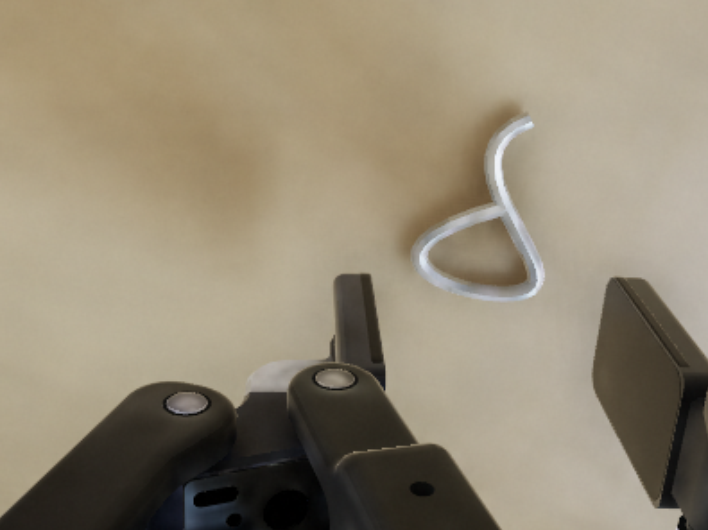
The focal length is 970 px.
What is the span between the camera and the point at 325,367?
125 millimetres

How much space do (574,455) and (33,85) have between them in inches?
5.15

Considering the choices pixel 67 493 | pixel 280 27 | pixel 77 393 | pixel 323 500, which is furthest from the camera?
pixel 77 393

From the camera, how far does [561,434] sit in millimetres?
204

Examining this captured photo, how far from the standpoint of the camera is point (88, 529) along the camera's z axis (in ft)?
0.306

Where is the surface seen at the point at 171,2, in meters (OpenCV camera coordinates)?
(-0.031, -0.045, 0.167)

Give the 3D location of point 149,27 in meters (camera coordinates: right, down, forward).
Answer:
(-0.035, -0.041, 0.168)

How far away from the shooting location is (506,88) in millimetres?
175

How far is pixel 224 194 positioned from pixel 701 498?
0.097 metres

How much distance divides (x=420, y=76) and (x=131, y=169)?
0.055m

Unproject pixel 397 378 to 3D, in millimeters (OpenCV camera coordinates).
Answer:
(9, 23, 197)

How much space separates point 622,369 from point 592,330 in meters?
0.037

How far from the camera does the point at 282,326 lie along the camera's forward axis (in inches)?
7.54

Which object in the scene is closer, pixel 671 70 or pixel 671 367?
pixel 671 367

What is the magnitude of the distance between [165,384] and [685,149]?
0.360 ft

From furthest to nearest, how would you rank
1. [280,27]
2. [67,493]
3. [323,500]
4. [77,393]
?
[77,393]
[280,27]
[323,500]
[67,493]

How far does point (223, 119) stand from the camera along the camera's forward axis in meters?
0.175

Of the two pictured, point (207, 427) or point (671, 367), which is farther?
point (671, 367)

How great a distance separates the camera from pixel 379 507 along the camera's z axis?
0.091 metres

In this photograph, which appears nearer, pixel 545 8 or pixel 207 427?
pixel 207 427

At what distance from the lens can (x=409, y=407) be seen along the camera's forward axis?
0.200m

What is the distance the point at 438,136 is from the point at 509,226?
21mm

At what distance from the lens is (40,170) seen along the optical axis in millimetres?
177
